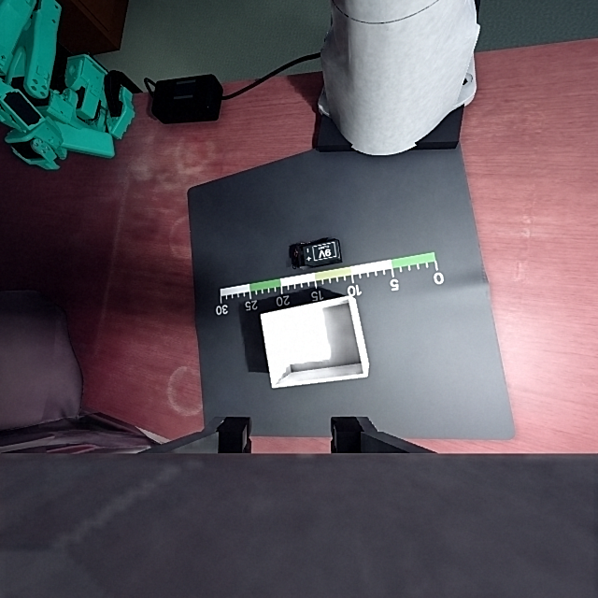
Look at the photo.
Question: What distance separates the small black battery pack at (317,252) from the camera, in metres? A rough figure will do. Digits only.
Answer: 0.33

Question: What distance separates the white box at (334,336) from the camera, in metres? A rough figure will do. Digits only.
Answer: 0.33

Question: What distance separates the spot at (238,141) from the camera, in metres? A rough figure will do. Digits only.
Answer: 0.40

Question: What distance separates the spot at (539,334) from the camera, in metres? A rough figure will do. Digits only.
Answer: 0.27

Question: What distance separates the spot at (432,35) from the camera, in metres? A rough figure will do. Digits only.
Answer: 0.20

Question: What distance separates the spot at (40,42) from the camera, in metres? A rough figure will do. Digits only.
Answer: 0.36

